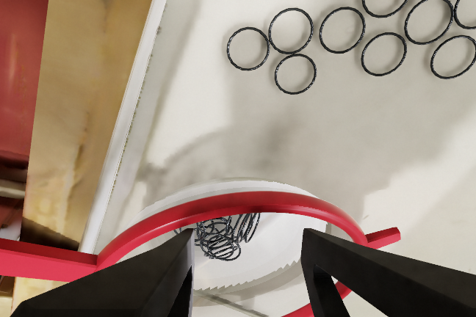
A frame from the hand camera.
What's the grasp width for the dark metal ring at (269, 28)?
[A] 6.6 cm
[B] 1.9 cm
[C] 3.6 cm
[D] 12.4 cm
[B]
